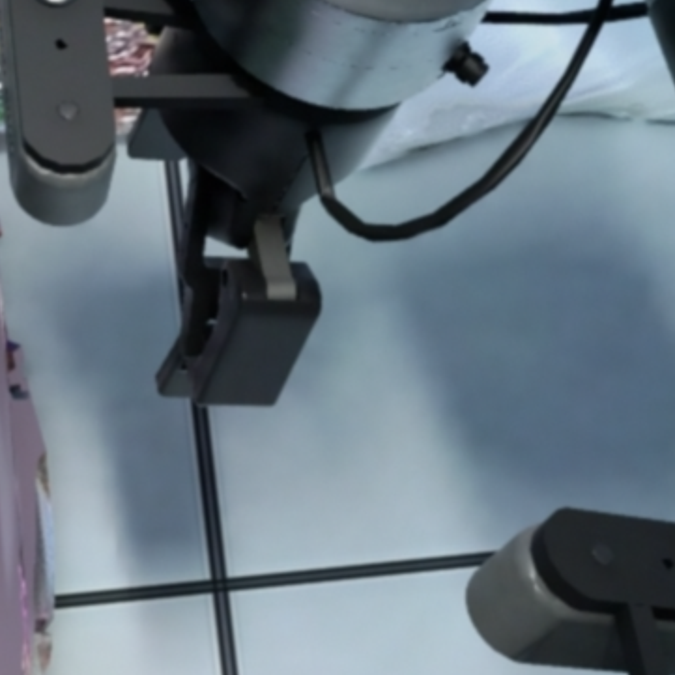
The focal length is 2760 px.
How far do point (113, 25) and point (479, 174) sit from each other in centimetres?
17.2

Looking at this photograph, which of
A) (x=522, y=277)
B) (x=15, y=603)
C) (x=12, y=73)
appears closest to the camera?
(x=12, y=73)

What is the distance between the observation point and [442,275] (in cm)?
113.7

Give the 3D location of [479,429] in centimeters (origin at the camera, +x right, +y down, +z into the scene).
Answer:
(5.7, 3.7, 110.7)

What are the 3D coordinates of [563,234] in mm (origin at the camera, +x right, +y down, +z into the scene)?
(94, -43, 1149)

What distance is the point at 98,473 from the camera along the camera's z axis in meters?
1.09

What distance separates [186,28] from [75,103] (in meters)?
0.05

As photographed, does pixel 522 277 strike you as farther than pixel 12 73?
Yes

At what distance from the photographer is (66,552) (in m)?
1.07

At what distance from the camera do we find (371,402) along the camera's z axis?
1.11m

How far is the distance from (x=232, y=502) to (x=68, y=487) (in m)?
0.07

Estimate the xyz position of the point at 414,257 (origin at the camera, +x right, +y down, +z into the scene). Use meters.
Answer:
(0.032, -0.033, 1.140)

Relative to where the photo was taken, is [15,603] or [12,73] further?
[15,603]

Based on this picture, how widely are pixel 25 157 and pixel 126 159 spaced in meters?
0.38

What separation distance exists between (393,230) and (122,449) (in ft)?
1.09

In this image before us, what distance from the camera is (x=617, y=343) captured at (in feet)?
3.70

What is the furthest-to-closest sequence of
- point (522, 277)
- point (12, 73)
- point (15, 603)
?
point (522, 277) → point (15, 603) → point (12, 73)

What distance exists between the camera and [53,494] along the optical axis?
3.556 ft

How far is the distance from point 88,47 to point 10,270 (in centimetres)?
34.9

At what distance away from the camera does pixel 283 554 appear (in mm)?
1078

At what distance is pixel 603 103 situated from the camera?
1.17 metres

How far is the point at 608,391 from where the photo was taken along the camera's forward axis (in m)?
1.12
